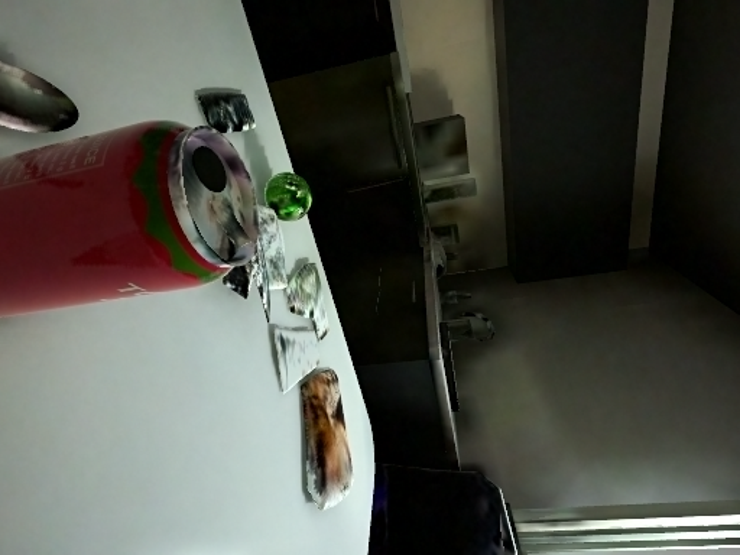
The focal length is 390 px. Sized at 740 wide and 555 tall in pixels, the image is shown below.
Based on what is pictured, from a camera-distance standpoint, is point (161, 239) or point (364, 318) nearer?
point (161, 239)

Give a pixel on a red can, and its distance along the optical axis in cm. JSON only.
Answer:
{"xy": [194, 201], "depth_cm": 14.1}

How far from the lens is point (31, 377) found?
0.621ft

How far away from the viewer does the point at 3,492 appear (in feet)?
0.563

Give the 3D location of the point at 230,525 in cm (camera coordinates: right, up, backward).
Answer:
(-11.6, -20.6, -32.5)

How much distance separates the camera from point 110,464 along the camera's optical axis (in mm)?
224

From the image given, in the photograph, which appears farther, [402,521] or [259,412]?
[402,521]

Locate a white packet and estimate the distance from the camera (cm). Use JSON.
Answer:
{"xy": [304, 360], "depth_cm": 52.2}

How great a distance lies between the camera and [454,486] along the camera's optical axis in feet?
4.037

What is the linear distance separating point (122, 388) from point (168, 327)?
57 millimetres

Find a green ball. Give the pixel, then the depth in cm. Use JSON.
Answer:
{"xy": [281, 194], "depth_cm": 47.0}

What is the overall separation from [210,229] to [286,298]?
366mm

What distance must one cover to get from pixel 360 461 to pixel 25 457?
64.3 cm

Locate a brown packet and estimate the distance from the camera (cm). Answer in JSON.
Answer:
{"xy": [318, 422], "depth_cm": 50.9}

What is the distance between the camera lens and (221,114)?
39.9 centimetres

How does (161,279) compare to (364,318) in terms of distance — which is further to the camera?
(364,318)

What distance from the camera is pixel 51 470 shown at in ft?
0.631

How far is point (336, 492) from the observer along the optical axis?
1.698 ft

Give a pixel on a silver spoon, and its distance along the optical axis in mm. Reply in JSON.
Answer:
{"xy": [32, 104], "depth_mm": 204}

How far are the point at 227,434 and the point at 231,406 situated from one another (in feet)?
0.076

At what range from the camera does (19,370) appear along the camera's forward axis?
0.185m

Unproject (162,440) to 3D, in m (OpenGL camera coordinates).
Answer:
(-0.141, -0.111, -0.266)
